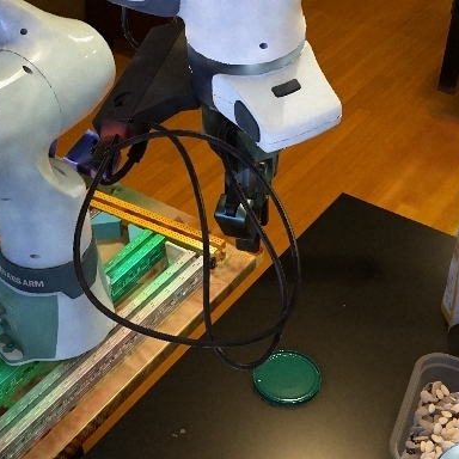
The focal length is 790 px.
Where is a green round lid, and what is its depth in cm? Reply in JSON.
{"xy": [294, 389], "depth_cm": 99.6}
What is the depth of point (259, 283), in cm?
115.4
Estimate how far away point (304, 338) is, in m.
1.071
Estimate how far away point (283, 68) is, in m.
0.558
